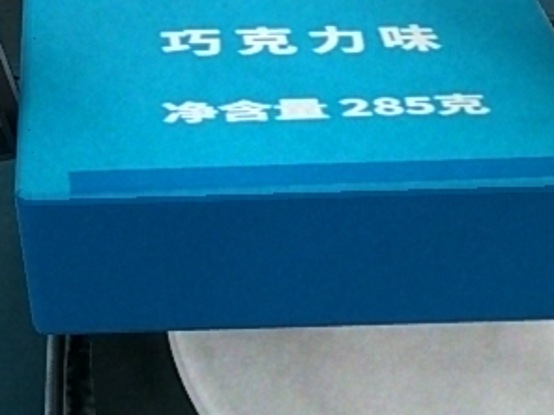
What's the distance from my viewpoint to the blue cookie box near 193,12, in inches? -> About 11.2 inches.
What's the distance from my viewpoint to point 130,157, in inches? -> About 9.4 inches.
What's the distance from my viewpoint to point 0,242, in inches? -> About 15.3 inches.
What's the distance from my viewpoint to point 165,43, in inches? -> About 10.8 inches.
